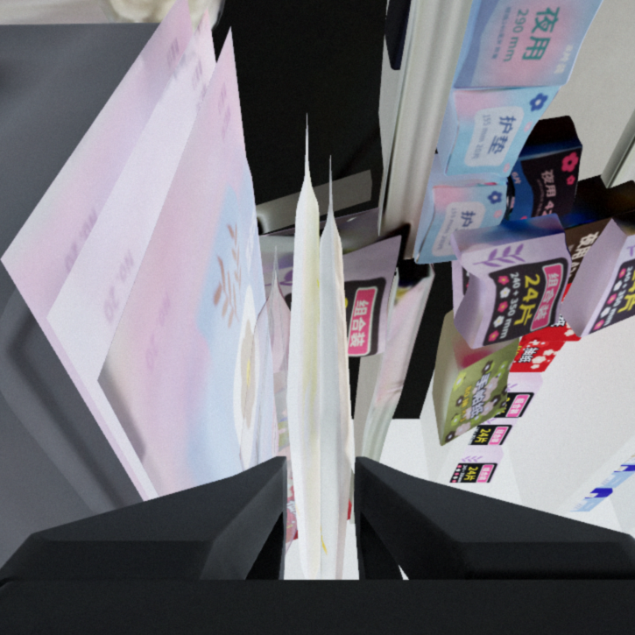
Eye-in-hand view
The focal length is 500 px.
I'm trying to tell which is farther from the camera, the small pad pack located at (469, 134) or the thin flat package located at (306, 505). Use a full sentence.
As for the small pad pack located at (469, 134) and the thin flat package located at (306, 505), the farther away is the small pad pack.
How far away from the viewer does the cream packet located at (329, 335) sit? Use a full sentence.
Along the camera's viewing axis, the cream packet located at (329, 335) is 21.7 cm out.
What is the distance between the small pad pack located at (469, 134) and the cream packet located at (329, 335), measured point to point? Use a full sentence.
Taking depth into account, the small pad pack located at (469, 134) and the cream packet located at (329, 335) are 39.1 cm apart.
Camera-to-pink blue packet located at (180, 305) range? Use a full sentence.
Looking through the camera, the pink blue packet located at (180, 305) is about 16.5 cm away.
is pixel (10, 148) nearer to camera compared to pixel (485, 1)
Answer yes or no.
yes
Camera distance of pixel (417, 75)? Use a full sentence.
The camera is separated from pixel (417, 75) by 46.7 cm.
